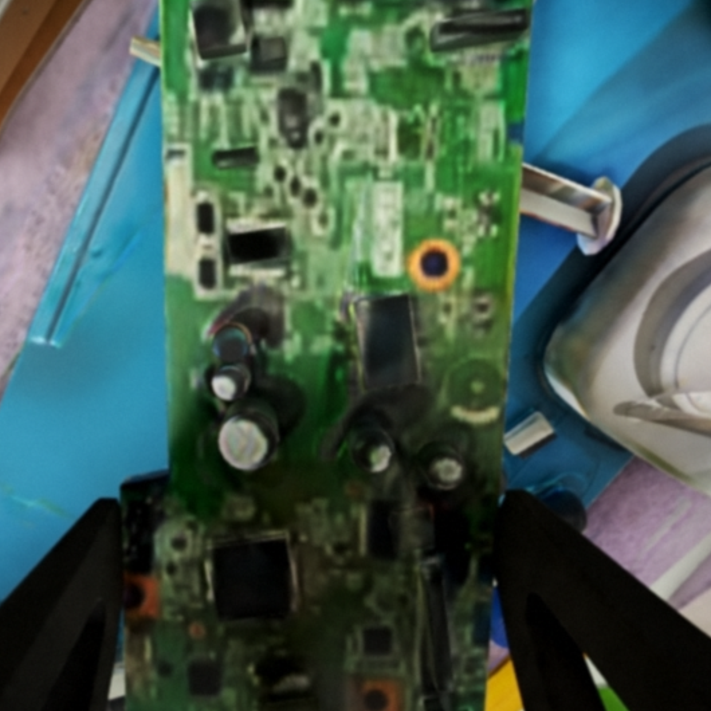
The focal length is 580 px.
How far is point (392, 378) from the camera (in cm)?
9.1
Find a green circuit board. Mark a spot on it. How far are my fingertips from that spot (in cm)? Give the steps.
Where the fingertips would meet: pixel (308, 518), depth: about 9.7 cm
Green circuit board: pixel (306, 183), depth: about 8.8 cm
Forward = object depth - fingertip depth = 8.8 - 9.7 = -0.9 cm
Right of the fingertips: about -0.1 cm
Down from the fingertips: about -5.3 cm
Total distance = sqrt(forward^2 + right^2 + down^2) = sqrt((-0.9)^2 + (-0.1)^2 + (-5.3)^2) = 5.4 cm
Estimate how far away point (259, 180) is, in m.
0.088
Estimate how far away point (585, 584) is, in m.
0.069
